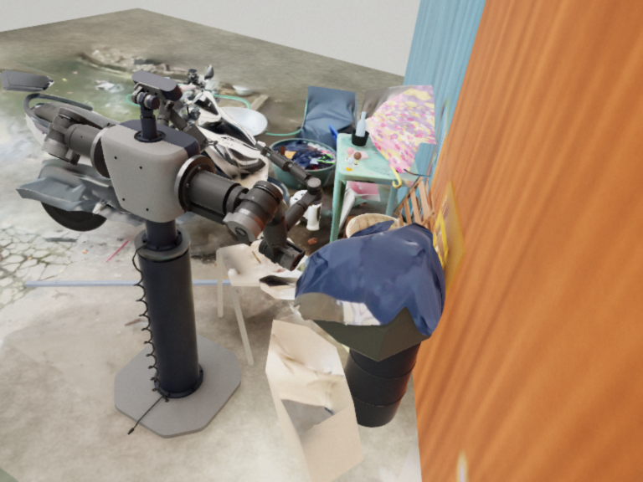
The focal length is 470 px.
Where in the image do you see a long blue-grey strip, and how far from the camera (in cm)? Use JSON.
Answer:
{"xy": [42, 284], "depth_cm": 252.2}

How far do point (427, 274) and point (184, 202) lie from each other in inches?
33.64

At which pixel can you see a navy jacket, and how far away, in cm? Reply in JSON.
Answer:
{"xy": [356, 287], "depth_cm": 164.8}

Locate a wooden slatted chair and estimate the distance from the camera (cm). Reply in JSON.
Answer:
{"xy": [425, 202], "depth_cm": 239.1}

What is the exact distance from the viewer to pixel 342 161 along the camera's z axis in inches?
107.65

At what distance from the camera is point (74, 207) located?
8.726 ft

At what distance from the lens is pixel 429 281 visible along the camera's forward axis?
166.6 cm

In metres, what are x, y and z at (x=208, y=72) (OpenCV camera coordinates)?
(-0.612, -0.910, 2.549)

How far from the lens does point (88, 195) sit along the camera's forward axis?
8.588ft

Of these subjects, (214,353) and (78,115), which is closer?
(78,115)

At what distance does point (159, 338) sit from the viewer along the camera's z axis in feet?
6.024

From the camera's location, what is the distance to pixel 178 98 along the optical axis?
136.3 centimetres

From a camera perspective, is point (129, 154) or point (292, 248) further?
point (292, 248)

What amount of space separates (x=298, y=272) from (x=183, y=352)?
22.67 inches

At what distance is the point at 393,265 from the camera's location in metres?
1.664

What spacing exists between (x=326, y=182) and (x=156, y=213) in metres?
2.323

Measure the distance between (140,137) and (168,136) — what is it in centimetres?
8.1

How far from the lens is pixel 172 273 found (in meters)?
1.646

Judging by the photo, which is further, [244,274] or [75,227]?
[75,227]

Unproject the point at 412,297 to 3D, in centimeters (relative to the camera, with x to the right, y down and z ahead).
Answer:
(30.9, 19.2, 160.7)
